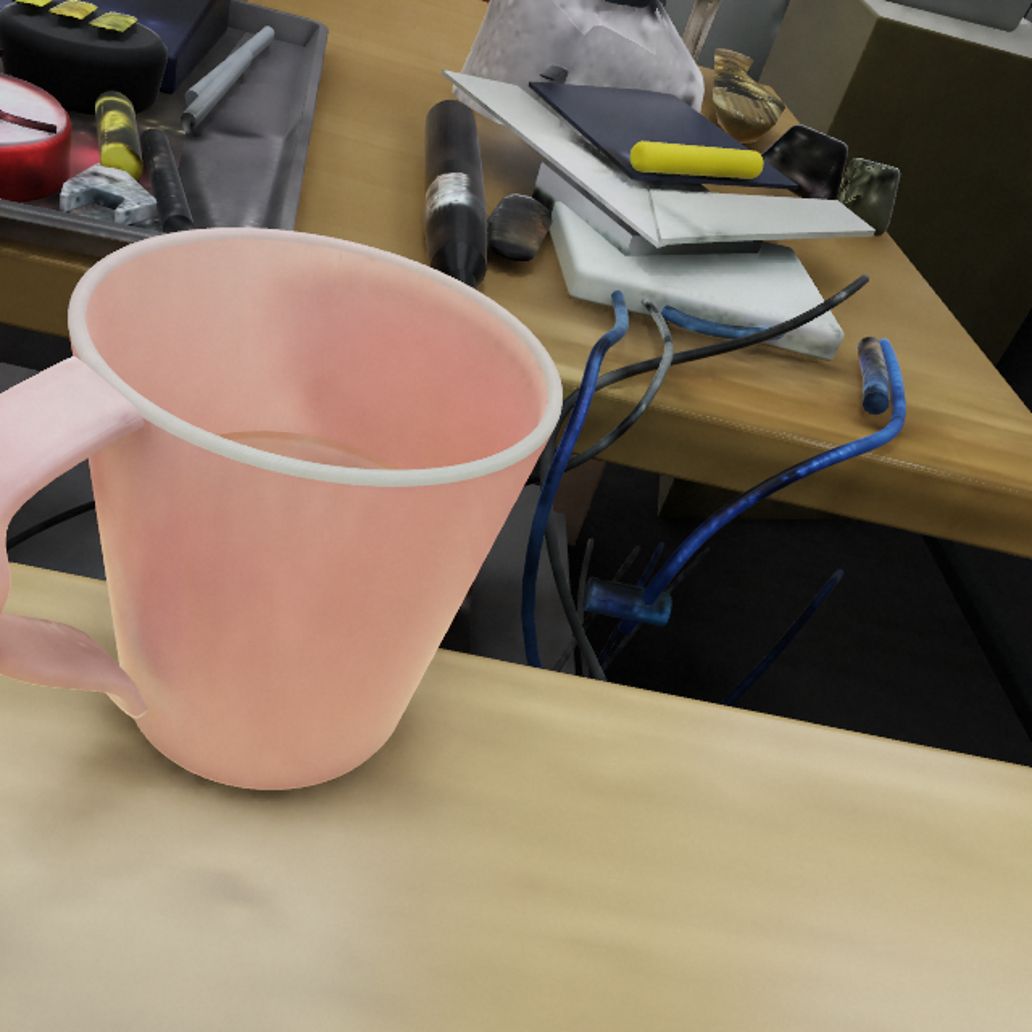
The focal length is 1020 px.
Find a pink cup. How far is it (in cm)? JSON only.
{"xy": [195, 378], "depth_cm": 15.5}
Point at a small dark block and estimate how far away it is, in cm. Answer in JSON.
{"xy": [521, 239], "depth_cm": 56.5}
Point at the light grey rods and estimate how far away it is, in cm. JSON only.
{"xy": [207, 99], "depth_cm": 60.0}
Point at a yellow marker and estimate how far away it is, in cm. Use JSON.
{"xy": [740, 160], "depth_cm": 63.5}
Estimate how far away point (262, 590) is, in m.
0.120
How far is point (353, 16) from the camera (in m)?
0.933
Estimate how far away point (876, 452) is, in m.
0.498
